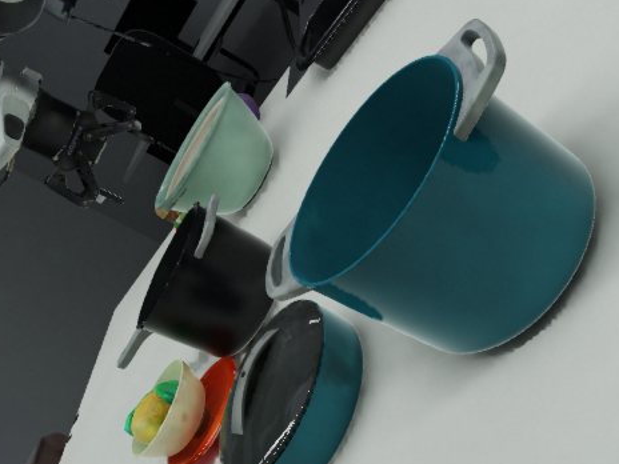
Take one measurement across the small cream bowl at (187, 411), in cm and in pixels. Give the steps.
True size: about 6.8 cm
Opposite edges: (160, 457), (194, 372)
Size in the image = sqrt((194 - 160)^2 + (457 - 372)^2) = 92 px
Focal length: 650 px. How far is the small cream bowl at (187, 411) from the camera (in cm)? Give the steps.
Distance from the camera = focal length * true size / size in the image = 650 * 6.8 / 92 = 48.0 cm
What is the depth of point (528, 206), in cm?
23.8
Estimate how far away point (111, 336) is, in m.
1.137
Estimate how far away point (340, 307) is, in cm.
41.9
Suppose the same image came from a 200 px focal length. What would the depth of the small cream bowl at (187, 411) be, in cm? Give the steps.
Distance from the camera = focal length * true size / size in the image = 200 * 6.8 / 92 = 14.8 cm
